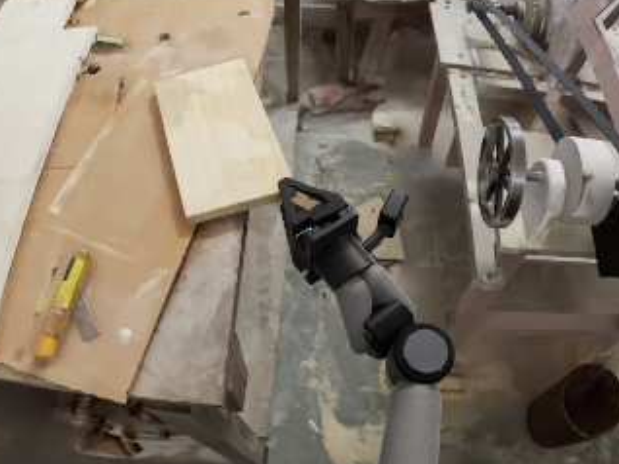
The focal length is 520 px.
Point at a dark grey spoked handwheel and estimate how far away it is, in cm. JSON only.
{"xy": [516, 160], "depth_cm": 55.0}
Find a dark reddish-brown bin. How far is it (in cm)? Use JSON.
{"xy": [586, 392], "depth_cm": 104.0}
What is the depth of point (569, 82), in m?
0.678
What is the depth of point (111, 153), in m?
0.689
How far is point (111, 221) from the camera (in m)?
0.631
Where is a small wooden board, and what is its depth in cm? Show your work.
Location: (215, 151)
Edges: (169, 153), (272, 126)
Span in the image = sqrt((272 - 169)^2 + (153 - 126)^2) = 106 px
Physical span ≈ 13.6 cm
Depth = focal length * physical span / span in the image = 520 * 13.6 / 106 = 66.7 cm
